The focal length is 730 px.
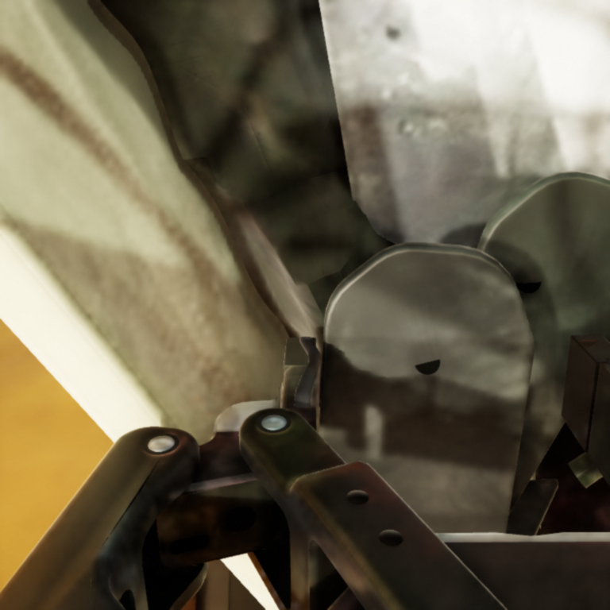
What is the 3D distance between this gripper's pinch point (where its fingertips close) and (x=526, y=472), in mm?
38

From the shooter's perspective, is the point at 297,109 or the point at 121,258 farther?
the point at 297,109

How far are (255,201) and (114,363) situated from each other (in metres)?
0.071

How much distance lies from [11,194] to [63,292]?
1.7 cm

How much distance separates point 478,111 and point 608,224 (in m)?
0.039

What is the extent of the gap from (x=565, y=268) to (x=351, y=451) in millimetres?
65

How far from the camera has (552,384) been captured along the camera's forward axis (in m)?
0.175

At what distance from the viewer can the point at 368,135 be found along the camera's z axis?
0.165 m

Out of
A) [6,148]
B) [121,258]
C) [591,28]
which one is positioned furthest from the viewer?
[591,28]

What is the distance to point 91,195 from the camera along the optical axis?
0.134 m

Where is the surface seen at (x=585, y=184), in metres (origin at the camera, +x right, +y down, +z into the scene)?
(0.062, -0.027, 0.161)

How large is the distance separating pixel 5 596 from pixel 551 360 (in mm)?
130

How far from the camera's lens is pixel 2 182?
0.107 meters

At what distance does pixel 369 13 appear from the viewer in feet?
0.487

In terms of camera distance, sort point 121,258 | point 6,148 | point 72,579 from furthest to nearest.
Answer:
point 121,258 → point 6,148 → point 72,579

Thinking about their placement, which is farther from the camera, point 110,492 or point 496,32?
point 496,32

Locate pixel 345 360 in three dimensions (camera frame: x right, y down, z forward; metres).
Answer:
(0.009, 0.013, 0.165)

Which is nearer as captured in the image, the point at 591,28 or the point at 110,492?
the point at 110,492

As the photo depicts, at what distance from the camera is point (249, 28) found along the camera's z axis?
0.157 meters

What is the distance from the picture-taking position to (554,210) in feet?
0.536

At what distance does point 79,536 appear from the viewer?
0.315 ft

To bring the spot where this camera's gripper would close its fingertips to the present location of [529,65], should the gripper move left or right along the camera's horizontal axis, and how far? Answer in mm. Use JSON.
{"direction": "right", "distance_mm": 19}

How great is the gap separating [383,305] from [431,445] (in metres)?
0.036

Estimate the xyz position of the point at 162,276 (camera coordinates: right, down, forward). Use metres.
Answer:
(-0.031, -0.006, 0.155)

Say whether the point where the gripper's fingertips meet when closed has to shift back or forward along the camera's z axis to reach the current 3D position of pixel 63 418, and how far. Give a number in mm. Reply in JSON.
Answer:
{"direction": "forward", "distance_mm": 86}

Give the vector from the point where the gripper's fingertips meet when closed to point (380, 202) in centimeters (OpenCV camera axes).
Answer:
(-1.3, -3.9, 0.3)

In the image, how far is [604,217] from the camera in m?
0.163
